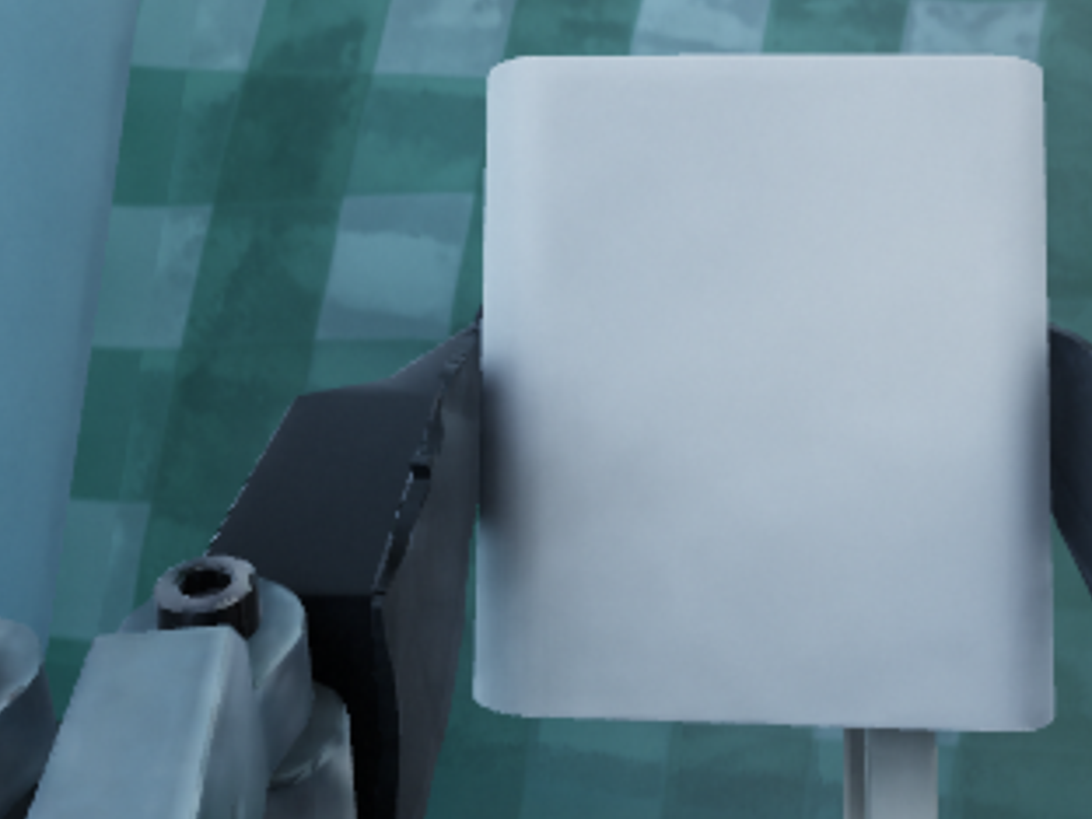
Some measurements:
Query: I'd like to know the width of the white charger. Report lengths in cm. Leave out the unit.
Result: 5.0
